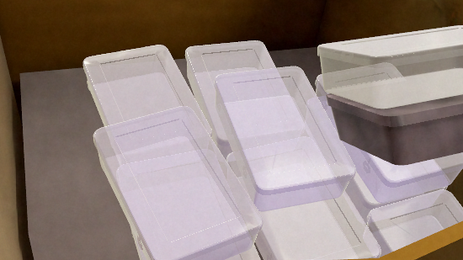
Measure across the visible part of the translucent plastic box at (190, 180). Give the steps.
Actual size ≈ 10.2 cm
Edge pixels: (124, 213), (227, 163)
Size in pixels = √((227 − 124)² + (213 − 163)²) = 114 px
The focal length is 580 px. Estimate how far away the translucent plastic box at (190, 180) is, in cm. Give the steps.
Depth = focal length × actual size / size in pixels = 580 × 10.2 / 114 = 51.9 cm
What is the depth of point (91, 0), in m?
0.67
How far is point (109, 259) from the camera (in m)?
0.54
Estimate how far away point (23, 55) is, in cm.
69.7
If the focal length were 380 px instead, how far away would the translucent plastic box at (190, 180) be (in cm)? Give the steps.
Depth = focal length × actual size / size in pixels = 380 × 10.2 / 114 = 34.0 cm
